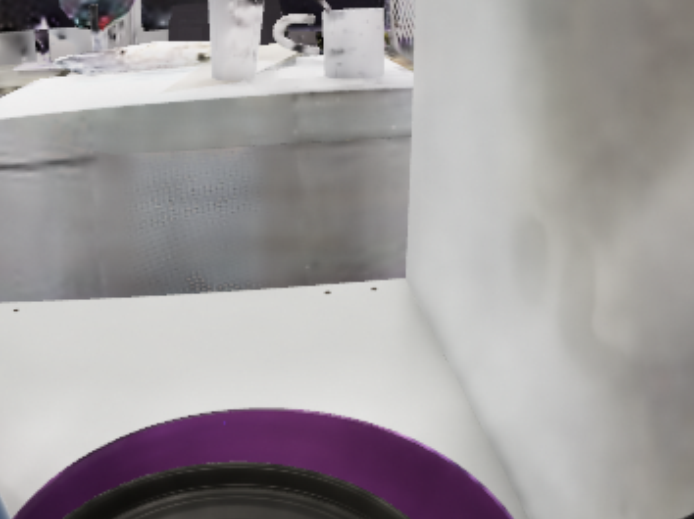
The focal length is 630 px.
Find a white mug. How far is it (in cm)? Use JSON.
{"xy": [355, 34], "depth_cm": 64.1}
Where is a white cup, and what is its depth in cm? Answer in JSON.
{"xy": [228, 55], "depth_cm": 66.5}
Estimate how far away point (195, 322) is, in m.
0.39
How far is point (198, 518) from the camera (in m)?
0.08
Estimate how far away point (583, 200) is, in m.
0.20
